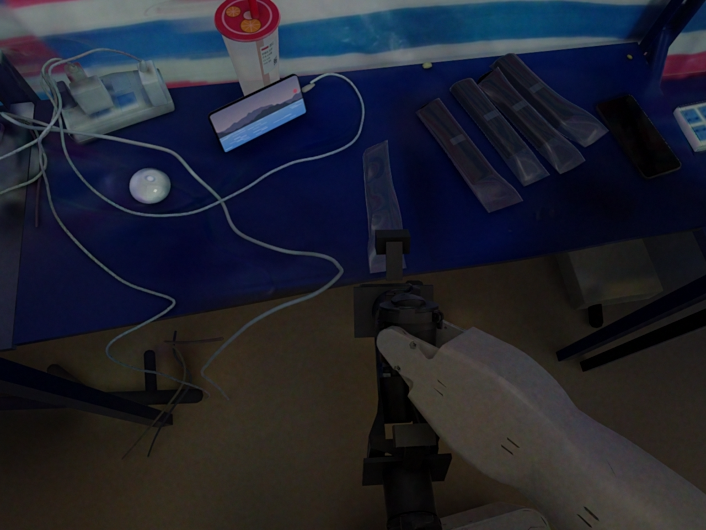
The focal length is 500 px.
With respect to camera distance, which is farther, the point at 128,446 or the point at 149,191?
the point at 128,446

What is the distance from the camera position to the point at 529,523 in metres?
1.09

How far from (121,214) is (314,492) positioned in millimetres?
910

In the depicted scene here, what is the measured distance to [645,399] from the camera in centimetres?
144.6

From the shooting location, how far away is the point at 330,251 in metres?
0.77

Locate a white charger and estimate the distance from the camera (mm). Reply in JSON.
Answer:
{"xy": [151, 79], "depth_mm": 772}

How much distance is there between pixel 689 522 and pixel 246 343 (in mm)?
1228

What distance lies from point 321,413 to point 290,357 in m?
0.18

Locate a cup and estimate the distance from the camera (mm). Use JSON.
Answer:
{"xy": [252, 51], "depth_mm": 717}

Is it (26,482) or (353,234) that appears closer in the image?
(353,234)

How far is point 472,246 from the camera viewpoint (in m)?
0.78

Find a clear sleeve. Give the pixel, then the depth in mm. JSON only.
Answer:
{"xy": [444, 127], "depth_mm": 835}

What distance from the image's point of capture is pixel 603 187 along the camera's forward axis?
828 mm

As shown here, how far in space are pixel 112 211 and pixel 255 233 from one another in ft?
0.74

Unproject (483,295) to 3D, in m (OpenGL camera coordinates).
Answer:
(0.404, -0.095, -1.548)

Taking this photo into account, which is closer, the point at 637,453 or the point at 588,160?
the point at 637,453

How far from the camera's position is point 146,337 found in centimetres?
146.1

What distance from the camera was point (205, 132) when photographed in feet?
2.75

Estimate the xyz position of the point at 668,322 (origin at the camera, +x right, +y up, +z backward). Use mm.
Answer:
(971, -176, -1538)

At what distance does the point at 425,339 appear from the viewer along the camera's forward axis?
49.4cm
